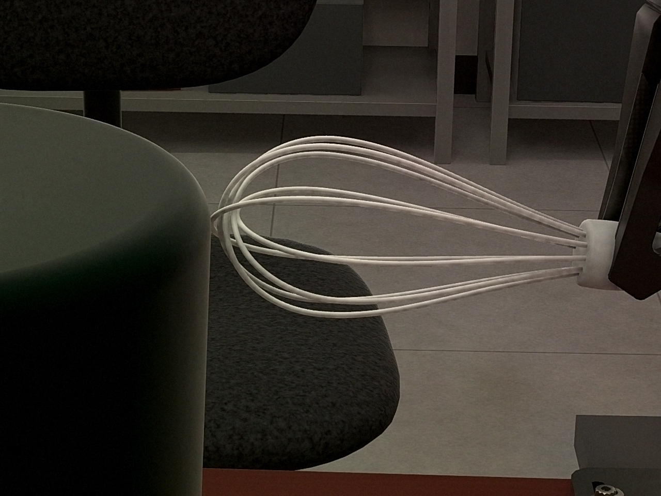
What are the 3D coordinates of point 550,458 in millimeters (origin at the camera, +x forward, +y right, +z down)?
(2430, 277, 265)

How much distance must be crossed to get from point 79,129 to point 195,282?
0.254 ft

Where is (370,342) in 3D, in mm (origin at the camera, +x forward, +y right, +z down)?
(1562, 32, 77)

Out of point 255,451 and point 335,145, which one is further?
point 255,451

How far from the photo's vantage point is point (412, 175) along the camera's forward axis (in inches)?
22.98

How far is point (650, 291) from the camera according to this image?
1.884 feet

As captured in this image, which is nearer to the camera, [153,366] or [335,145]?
[153,366]

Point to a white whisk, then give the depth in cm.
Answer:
(592, 237), 57.3 cm

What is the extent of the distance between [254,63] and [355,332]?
1.032 ft

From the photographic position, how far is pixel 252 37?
1746 millimetres

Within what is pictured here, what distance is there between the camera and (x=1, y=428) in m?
0.42

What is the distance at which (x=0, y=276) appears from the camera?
0.42 meters

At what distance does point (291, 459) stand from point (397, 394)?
0.417 ft

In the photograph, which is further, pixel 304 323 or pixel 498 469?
pixel 498 469

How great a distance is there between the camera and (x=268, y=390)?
1.46 meters

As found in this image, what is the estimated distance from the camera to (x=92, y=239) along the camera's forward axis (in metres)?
0.44

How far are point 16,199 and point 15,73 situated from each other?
1.29m

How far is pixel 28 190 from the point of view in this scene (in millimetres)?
474
